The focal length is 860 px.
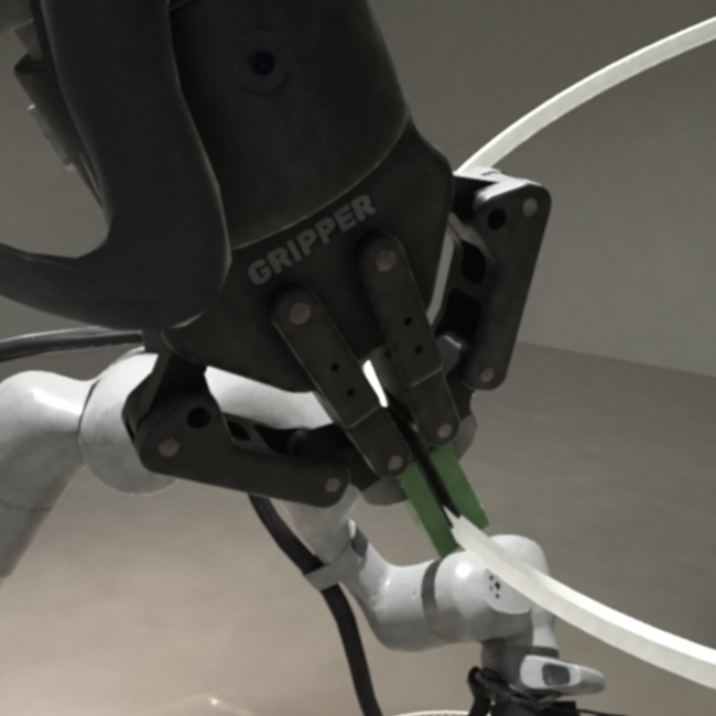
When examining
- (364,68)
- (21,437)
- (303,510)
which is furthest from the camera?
(303,510)

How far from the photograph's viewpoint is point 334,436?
0.245m

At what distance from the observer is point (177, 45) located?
0.519 ft

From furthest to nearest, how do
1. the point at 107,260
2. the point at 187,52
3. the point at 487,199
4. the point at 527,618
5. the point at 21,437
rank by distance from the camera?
1. the point at 527,618
2. the point at 21,437
3. the point at 487,199
4. the point at 187,52
5. the point at 107,260

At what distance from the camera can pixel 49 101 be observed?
0.173m

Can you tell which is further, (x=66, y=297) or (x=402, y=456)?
(x=402, y=456)

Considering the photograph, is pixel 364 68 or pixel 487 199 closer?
pixel 364 68

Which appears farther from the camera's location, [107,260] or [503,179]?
[503,179]

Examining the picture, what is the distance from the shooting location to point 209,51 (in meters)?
0.160

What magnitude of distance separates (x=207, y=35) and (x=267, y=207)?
0.034m

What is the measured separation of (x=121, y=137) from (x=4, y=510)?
0.730 meters

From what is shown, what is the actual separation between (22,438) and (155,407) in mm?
615

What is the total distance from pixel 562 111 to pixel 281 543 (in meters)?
0.591

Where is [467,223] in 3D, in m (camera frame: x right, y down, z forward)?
(0.029, -0.035, 0.230)

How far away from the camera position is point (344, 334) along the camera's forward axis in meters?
0.222

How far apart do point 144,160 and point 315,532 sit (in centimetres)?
77.7

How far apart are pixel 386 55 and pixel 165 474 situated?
11.0 cm

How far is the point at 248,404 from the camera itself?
0.797m

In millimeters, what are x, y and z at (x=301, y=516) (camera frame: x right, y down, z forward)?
(-57, 159, 862)

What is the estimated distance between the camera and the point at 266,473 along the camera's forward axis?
8.84 inches

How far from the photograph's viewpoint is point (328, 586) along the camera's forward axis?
951 millimetres

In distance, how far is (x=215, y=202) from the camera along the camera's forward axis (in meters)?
0.142

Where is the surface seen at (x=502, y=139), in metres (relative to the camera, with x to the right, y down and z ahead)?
(0.082, -0.123, 0.494)
